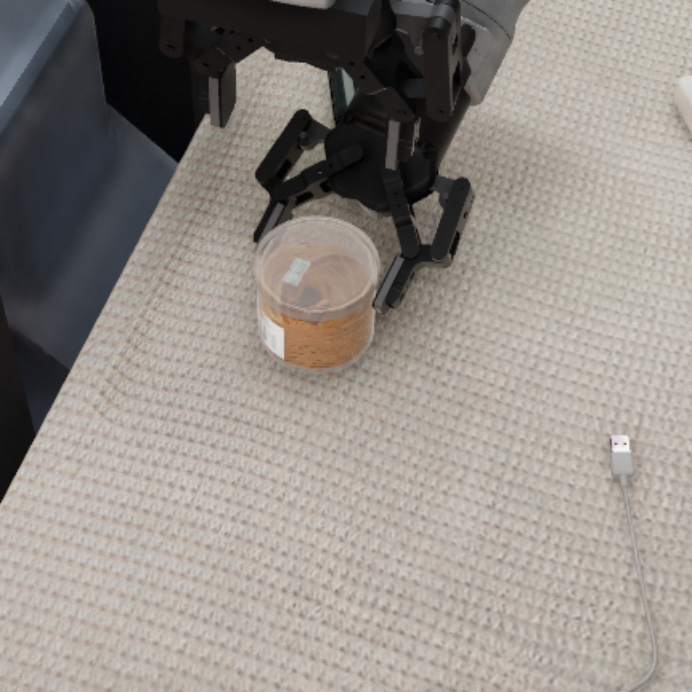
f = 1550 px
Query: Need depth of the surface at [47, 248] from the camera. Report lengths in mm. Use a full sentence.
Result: From the lens, the surface at [47, 248] is about 1291 millimeters away.
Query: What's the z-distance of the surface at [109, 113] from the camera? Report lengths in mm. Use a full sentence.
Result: The surface at [109, 113] has a depth from the camera of 1393 millimeters.
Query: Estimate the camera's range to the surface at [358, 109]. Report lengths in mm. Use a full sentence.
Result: From the lens, the surface at [358, 109] is about 1038 millimeters away.
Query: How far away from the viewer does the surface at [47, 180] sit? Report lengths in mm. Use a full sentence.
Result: Measured from the camera, the surface at [47, 180] is 1252 millimeters away.
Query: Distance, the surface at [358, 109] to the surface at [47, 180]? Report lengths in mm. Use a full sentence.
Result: In the real scene, the surface at [358, 109] and the surface at [47, 180] are separated by 331 millimeters, point to point.
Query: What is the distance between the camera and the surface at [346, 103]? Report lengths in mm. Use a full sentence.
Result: The surface at [346, 103] is at a depth of 1196 millimeters.
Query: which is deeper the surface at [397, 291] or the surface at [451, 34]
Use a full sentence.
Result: Between the surface at [397, 291] and the surface at [451, 34], the greater distance from the camera belongs to the surface at [397, 291].
